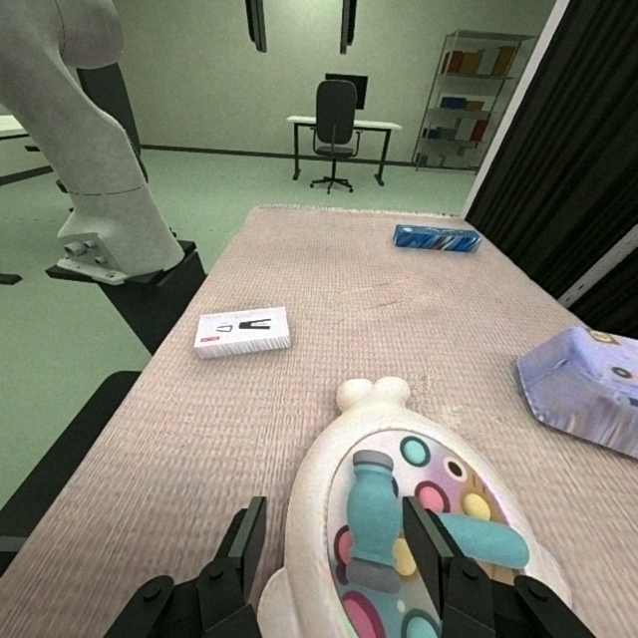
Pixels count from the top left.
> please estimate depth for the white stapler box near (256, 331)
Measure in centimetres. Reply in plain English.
Along the camera's viewing axis, the white stapler box near (256, 331) is 32.8 centimeters out.
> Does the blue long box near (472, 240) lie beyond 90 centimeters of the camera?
no
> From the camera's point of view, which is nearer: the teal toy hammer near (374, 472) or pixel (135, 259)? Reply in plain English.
Of the two, the teal toy hammer near (374, 472) and pixel (135, 259), the one nearest the camera is the teal toy hammer near (374, 472).
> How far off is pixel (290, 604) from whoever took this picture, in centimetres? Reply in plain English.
Pixel (290, 604) appears at a camera distance of 15.4 centimeters.
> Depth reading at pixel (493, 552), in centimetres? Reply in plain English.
Relative to the camera, pixel (493, 552) sits at a depth of 14.7 centimeters.
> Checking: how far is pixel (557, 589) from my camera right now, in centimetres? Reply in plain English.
The camera is separated from pixel (557, 589) by 16.7 centimeters.
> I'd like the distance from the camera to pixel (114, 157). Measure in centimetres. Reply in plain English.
In this image, the depth of pixel (114, 157) is roughly 34.1 centimeters.
